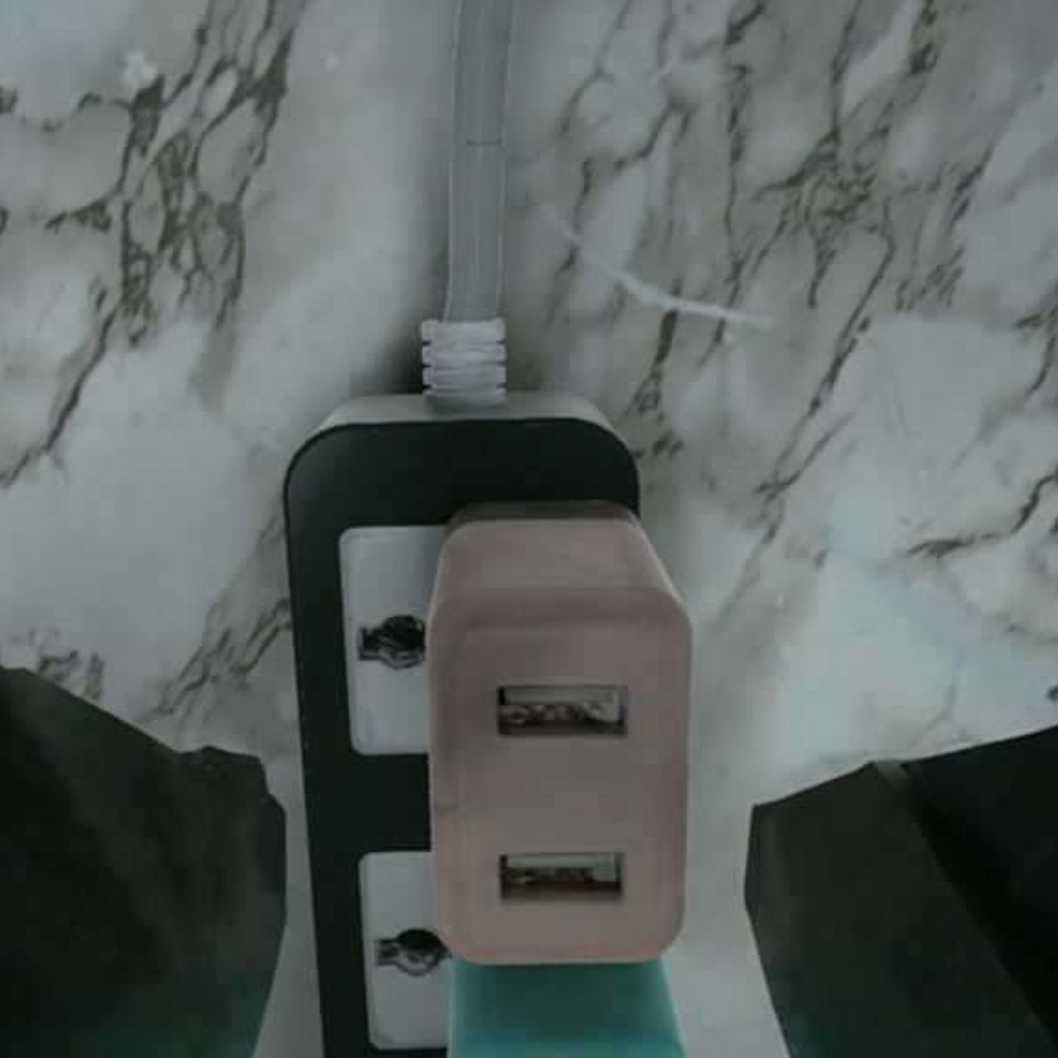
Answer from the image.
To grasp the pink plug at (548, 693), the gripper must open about 2.6 cm.
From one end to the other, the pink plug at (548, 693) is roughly 5.5 cm.
